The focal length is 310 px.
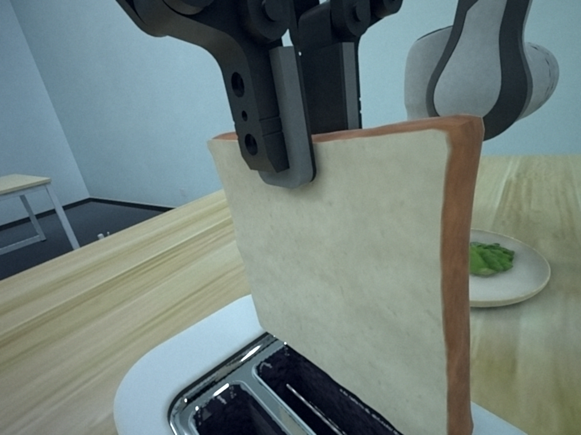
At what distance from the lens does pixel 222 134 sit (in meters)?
0.135

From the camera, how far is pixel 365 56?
175.4 cm

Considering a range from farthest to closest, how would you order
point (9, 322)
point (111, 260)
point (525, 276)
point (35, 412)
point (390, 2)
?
point (111, 260) → point (9, 322) → point (525, 276) → point (35, 412) → point (390, 2)

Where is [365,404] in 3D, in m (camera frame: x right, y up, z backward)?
(0.039, -0.098, -0.160)

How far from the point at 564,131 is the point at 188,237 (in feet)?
5.524

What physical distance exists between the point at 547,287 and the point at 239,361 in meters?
0.457

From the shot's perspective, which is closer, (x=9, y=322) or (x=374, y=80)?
(x=9, y=322)

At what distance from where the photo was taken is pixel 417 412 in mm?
97

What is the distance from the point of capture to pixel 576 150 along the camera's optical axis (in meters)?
1.403

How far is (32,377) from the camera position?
0.420m

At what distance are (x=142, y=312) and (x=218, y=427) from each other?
0.403m

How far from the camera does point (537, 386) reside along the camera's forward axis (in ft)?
0.995

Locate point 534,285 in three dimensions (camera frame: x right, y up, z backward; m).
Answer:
(0.339, -0.095, -0.428)

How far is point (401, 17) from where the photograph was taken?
1.584 meters

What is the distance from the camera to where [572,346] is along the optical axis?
0.338m

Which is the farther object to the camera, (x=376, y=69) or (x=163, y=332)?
(x=376, y=69)

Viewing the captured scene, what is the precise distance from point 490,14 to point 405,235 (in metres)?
0.332
